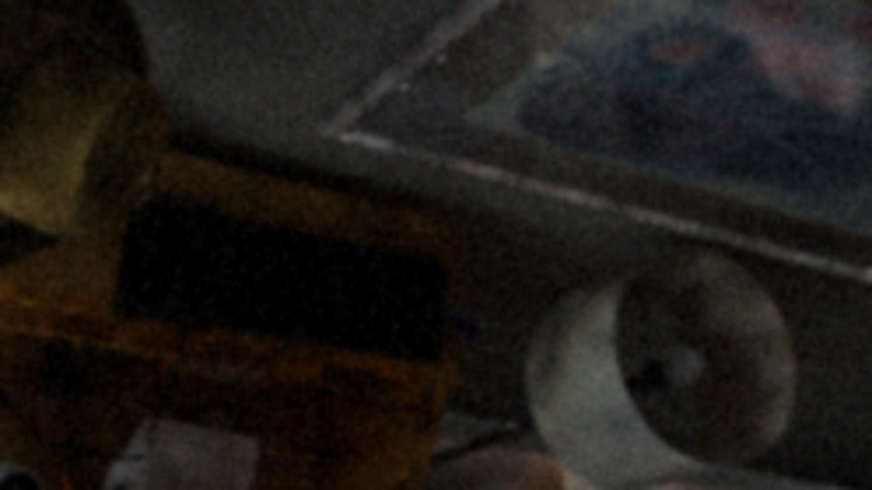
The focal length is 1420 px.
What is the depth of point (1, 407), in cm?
205.3
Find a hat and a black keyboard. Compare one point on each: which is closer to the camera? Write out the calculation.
Hat: pixel (26, 82), depth ~ 130.1 cm
Black keyboard: pixel (285, 281), depth ~ 181.1 cm
Comparison: 130.1 < 181.1
Closer: hat
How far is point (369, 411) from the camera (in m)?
2.096
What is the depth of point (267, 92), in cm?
174.2
